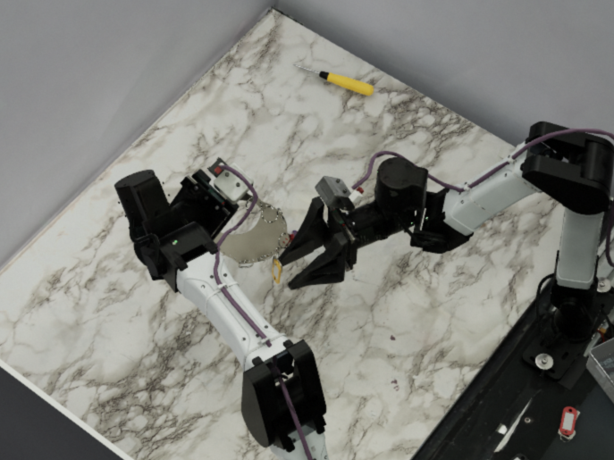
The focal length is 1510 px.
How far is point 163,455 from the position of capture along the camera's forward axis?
2230mm

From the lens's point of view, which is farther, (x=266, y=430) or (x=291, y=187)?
(x=291, y=187)

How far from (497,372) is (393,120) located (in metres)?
0.520

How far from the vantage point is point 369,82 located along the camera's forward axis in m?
2.679

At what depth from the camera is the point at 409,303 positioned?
2414 millimetres

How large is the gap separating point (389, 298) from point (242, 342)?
1.877ft

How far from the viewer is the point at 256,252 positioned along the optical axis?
2.216m

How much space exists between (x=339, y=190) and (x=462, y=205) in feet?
0.588

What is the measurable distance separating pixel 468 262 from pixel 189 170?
0.492 m

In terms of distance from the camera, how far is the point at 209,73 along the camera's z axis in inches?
105.09

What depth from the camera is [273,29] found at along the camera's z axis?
8.986 ft

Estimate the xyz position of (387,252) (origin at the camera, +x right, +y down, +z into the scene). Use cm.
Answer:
(13.1, 3.6, 246.9)

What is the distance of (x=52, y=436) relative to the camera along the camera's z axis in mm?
1284

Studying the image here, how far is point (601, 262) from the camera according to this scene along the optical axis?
98.33 inches

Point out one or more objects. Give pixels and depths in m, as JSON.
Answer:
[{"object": "flat ring shaped plate", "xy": [269, 224], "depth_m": 2.160}]

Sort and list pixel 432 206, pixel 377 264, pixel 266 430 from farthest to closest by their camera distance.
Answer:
1. pixel 377 264
2. pixel 432 206
3. pixel 266 430

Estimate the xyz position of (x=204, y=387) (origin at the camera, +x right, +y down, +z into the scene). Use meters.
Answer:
(-0.157, 0.240, 2.302)

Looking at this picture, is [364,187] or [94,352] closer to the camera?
[94,352]
